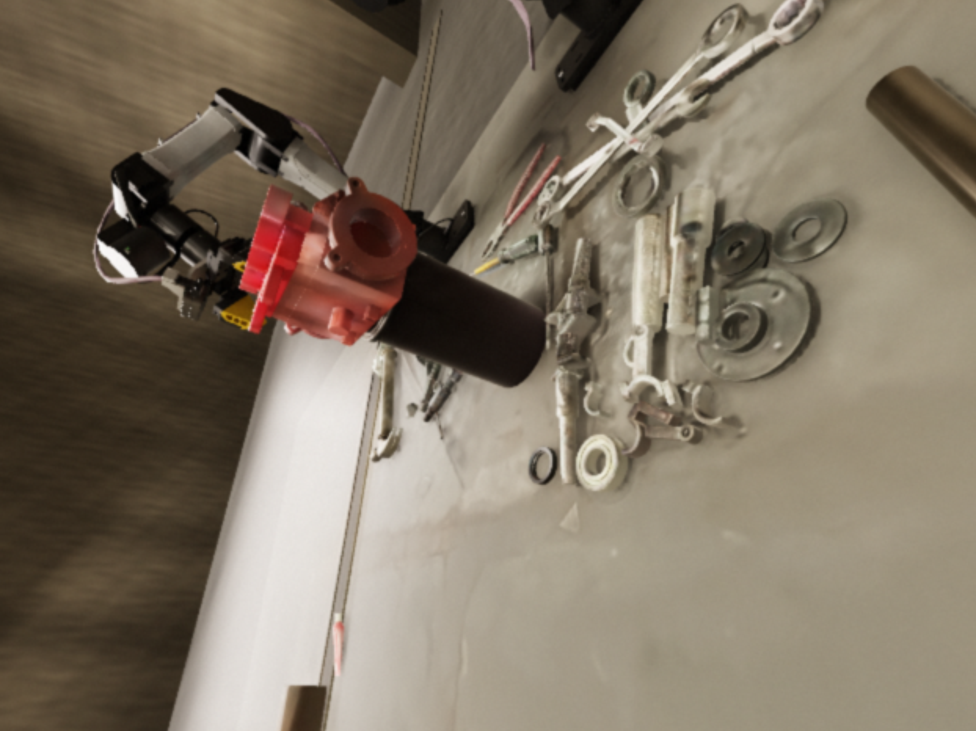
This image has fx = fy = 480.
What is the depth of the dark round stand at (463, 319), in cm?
58.2
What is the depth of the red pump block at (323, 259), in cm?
45.2
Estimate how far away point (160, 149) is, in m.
0.737
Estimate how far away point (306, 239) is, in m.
0.461
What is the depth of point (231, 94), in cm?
80.4
